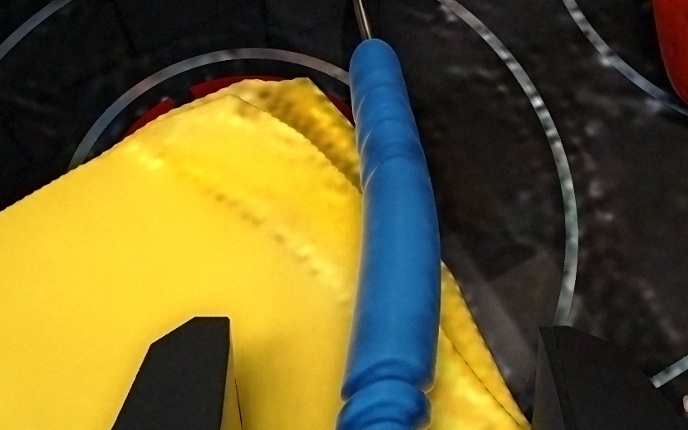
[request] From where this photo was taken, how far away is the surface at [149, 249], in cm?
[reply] around 14.9 centimetres
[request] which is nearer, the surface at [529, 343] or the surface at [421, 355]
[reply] the surface at [421, 355]
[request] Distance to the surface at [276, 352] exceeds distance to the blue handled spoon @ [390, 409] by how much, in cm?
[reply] around 2.4 centimetres
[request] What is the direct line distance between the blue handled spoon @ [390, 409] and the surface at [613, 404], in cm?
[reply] around 2.7 centimetres
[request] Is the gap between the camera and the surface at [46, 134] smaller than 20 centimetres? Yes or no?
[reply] yes
